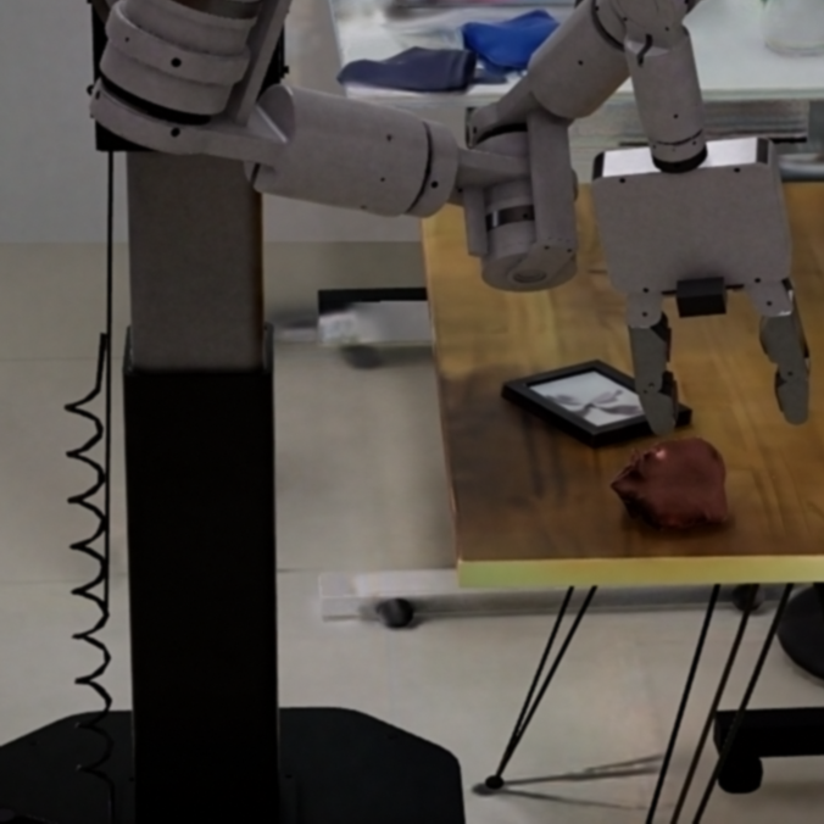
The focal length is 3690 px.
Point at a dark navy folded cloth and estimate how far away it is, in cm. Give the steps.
Location: (444, 67)
Edges: (345, 65), (475, 72)
Apparent span = sqrt((475 - 345)**2 + (72 - 65)**2) = 130 px
True span ~ 15.7 cm
Depth = focal length * true span / apparent span = 3690 * 15.7 / 130 = 445.6 cm
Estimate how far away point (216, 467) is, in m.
3.517
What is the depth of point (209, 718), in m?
3.615
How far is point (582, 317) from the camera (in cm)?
378.6
